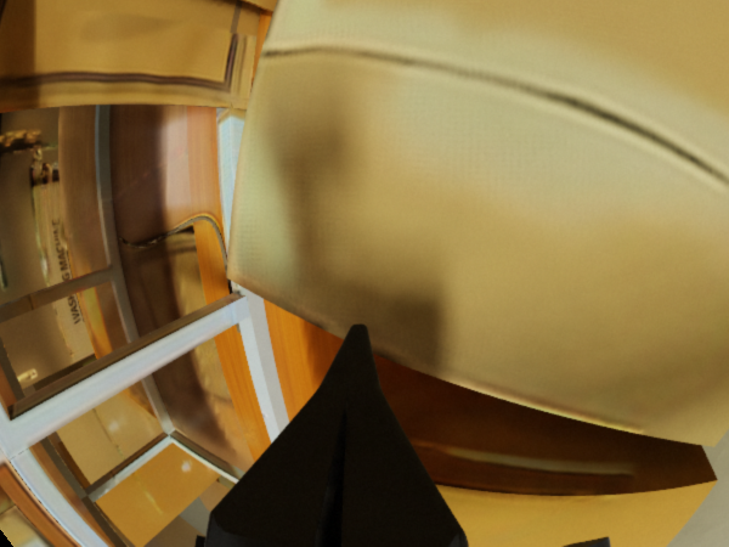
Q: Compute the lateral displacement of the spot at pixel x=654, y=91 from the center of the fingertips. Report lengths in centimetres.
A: 11.0 centimetres right.
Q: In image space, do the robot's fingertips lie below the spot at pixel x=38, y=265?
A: Yes.
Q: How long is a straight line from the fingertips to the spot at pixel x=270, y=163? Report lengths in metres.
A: ~0.092 metres.
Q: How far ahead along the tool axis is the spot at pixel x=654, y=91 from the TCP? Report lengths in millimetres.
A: ~34 millimetres.
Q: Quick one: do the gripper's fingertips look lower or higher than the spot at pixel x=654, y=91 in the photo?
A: Lower.
